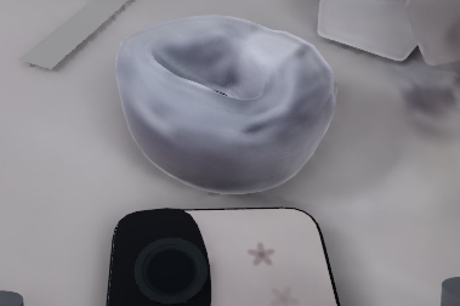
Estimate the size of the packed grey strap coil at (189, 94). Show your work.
Actual span ≈ 8.6 cm
Edges: (116, 73), (324, 134)
Span in the image = √((324 - 116)² + (134 - 73)²) = 217 px
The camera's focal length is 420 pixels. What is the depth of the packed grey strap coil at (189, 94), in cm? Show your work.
Distance from the camera = focal length · actual span / span in the image = 420 · 8.6 / 217 = 16.6 cm
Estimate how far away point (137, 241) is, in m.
0.146
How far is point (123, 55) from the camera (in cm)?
17.7
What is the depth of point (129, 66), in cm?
17.2
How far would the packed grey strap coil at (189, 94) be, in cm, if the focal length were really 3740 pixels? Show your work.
Distance from the camera = focal length · actual span / span in the image = 3740 · 8.6 / 217 = 148.2 cm
